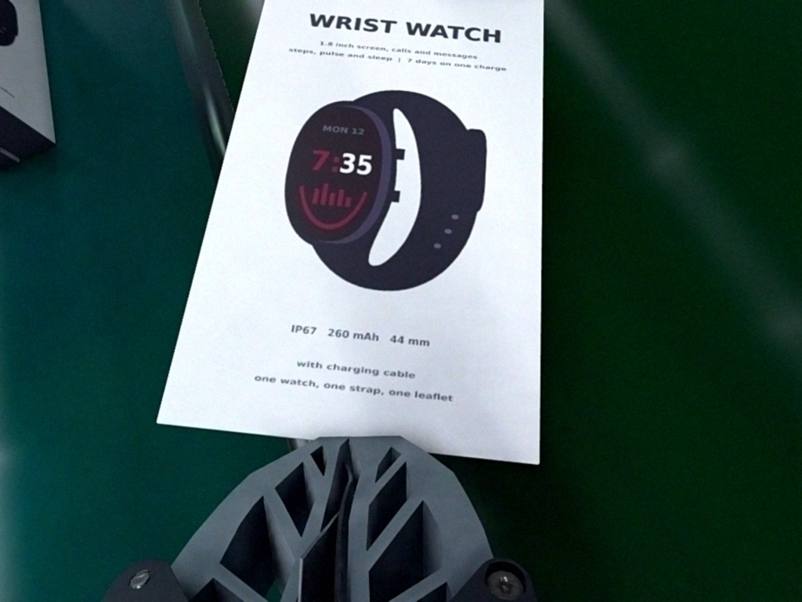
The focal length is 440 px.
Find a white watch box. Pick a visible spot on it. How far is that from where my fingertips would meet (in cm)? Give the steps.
Where the fingertips would meet: pixel (360, 450), depth: about 12.3 cm
White watch box: pixel (434, 186), depth: about 13.3 cm
Forward = object depth - fingertip depth = 13.3 - 12.3 = 1.0 cm
Right of the fingertips: about 2.1 cm
Down from the fingertips: about -7.7 cm
Straight-line distance = sqrt(forward^2 + right^2 + down^2) = sqrt(1.0^2 + 2.1^2 + (-7.7)^2) = 8.0 cm
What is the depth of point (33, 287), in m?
0.23
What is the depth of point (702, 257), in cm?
17.3
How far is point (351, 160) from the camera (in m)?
0.14
